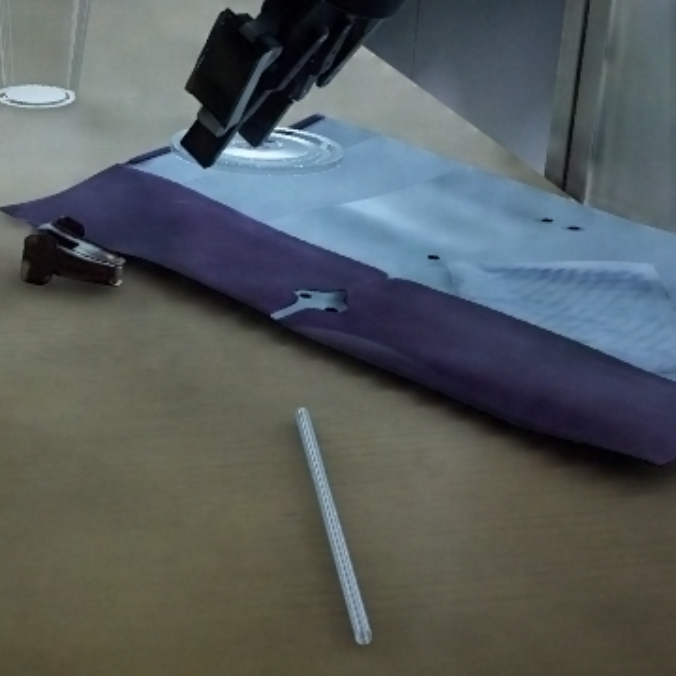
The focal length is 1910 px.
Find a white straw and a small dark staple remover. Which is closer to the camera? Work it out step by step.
White straw: pixel (353, 605), depth: about 74.2 cm
Small dark staple remover: pixel (64, 252), depth: about 105.7 cm
Compare the depths: 74.2 < 105.7
Closer to the camera: white straw
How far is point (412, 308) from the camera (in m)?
1.02
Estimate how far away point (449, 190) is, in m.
1.22
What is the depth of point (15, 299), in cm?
104.2
